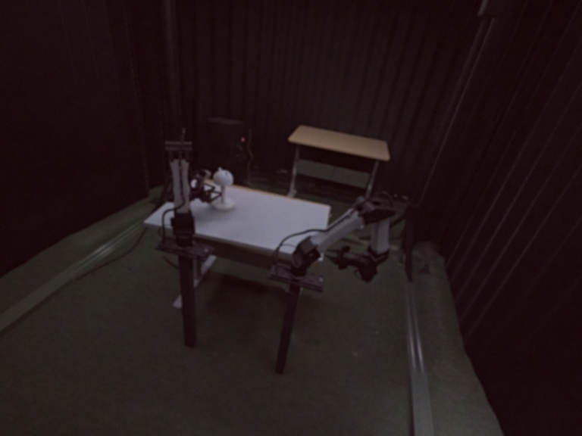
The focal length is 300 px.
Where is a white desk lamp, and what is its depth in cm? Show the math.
Location: (220, 176)
Edge pixels: (220, 211), (227, 171)
Size in the image = √((227 - 220)² + (211 - 171)²) = 41 px
Actual size ≈ 20.6 cm
Distance from the camera = focal length × actual size / size in the image = 300 × 20.6 / 41 = 150.7 cm
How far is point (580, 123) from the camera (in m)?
1.27
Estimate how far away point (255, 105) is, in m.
3.13
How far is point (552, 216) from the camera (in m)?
1.24
